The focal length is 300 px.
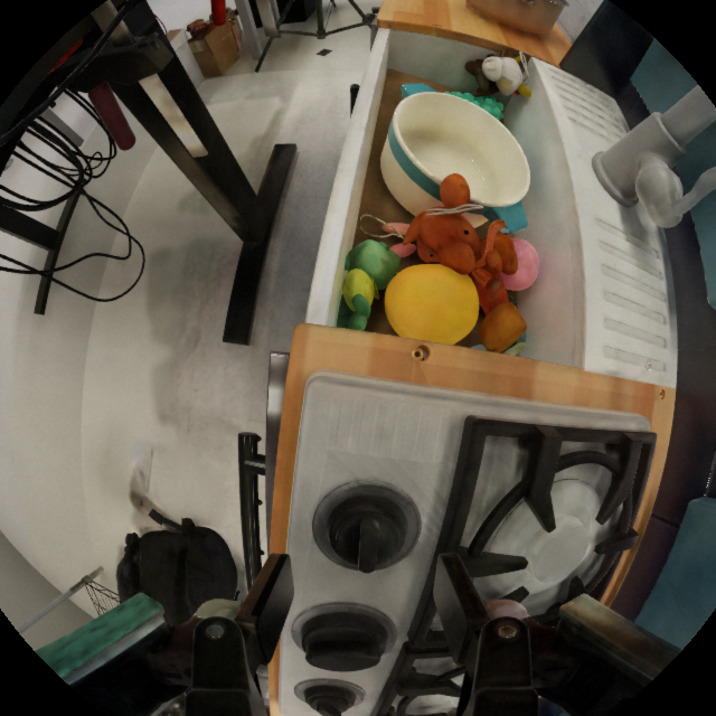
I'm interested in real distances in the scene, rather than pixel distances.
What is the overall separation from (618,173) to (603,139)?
0.250 ft

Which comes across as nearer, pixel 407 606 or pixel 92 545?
pixel 407 606

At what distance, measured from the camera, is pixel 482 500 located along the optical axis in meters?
0.123

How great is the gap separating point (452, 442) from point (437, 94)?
0.883ft

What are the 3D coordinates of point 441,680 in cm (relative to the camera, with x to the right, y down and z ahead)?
(5.0, 19.5, 10.1)

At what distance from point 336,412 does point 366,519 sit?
1.84 inches

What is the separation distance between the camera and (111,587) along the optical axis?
0.665m

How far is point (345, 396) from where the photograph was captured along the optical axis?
4.95 inches

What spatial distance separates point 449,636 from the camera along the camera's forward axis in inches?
2.37

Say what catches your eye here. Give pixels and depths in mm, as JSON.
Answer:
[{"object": "orange plush toy", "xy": [458, 245], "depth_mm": 169}, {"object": "stove knob", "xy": [376, 528], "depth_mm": 103}, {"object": "yellow lemon", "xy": [437, 299], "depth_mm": 168}, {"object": "green toy", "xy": [357, 297], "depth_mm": 183}]

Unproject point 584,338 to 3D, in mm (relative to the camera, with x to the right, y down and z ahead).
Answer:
(134, -12, 143)

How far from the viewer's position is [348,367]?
0.464 ft

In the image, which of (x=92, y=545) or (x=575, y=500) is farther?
(x=92, y=545)

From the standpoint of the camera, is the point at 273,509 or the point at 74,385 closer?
the point at 273,509

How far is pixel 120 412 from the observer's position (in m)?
0.708

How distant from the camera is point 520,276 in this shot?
202 millimetres

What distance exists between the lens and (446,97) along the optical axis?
185 mm

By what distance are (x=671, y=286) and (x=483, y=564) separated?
251mm
